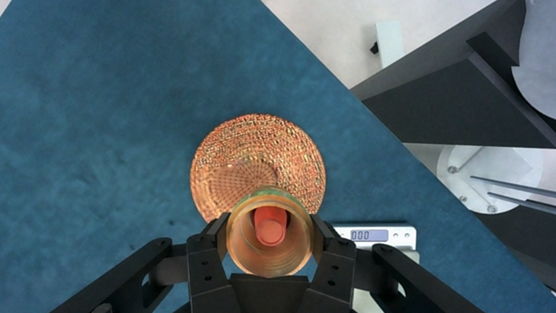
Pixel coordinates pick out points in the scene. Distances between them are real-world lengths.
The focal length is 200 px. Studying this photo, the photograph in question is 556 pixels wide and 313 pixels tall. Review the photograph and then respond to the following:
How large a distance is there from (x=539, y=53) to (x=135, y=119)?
0.41m

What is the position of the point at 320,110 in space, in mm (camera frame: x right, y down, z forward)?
(44, -51, 227)

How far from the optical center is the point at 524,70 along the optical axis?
0.21 metres

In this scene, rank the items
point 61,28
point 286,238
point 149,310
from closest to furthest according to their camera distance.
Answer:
1. point 149,310
2. point 286,238
3. point 61,28

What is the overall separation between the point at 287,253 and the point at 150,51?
0.25 meters

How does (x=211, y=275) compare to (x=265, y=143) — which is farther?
(x=265, y=143)

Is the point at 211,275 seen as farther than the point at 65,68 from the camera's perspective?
No

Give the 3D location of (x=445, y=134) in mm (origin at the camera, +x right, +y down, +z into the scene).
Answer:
(274, -37, 361)

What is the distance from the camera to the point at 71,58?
0.21 metres

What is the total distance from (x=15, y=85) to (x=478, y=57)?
20.67 inches

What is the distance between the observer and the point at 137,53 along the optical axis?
20.9 cm

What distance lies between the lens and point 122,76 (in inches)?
8.30

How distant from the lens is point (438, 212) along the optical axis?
0.24 m

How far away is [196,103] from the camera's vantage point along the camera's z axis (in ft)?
0.72

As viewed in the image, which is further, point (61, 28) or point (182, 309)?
point (61, 28)

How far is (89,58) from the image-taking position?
0.21 m

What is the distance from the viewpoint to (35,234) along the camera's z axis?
222mm

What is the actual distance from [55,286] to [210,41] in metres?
0.37

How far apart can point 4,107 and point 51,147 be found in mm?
74

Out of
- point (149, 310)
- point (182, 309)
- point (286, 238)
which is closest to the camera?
point (182, 309)

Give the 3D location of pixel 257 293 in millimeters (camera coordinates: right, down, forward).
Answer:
(-8, 48, 69)

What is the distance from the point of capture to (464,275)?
25.4 centimetres

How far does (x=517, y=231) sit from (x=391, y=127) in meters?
0.41
